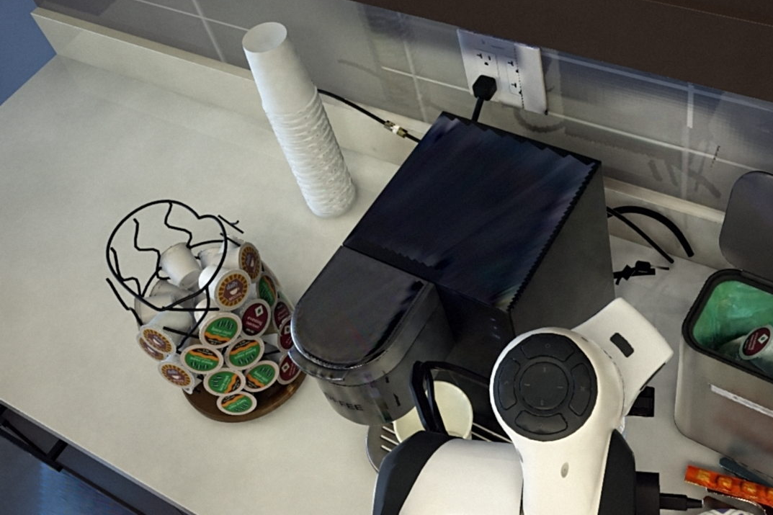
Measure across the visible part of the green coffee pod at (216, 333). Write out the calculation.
True size ≈ 5.1 cm
Opposite edges: (207, 347), (231, 312)
Apparent size = √((231 - 207)² + (347 - 312)²) = 42 px
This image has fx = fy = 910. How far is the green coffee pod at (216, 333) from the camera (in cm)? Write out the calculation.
Distance = focal length · true size / apparent size = 910 · 5.1 / 42 = 110.5 cm
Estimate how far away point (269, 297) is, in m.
1.14
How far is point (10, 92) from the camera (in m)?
2.18
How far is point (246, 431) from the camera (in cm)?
120.8
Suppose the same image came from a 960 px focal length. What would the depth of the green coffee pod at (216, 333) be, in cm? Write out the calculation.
Distance = focal length · true size / apparent size = 960 · 5.1 / 42 = 116.6 cm
